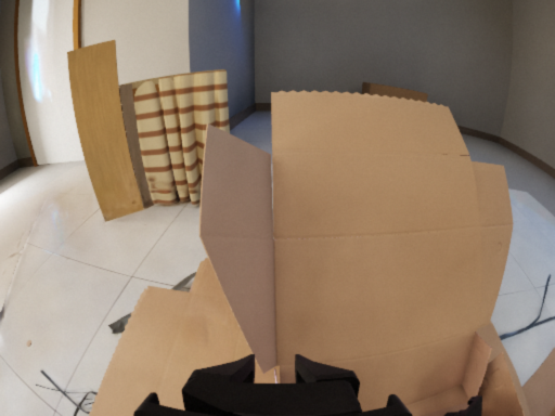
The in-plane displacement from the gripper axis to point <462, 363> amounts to 10.7 in right and 4.3 in down.
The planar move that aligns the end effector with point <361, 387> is 4.2 in right and 4.0 in down.
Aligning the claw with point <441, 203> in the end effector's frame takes 8.5 in right and 5.1 in up.
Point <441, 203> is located 10.7 in from the end effector's fingertips.
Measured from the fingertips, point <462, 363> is 12.0 in away.
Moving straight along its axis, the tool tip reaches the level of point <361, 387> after 3.4 in.
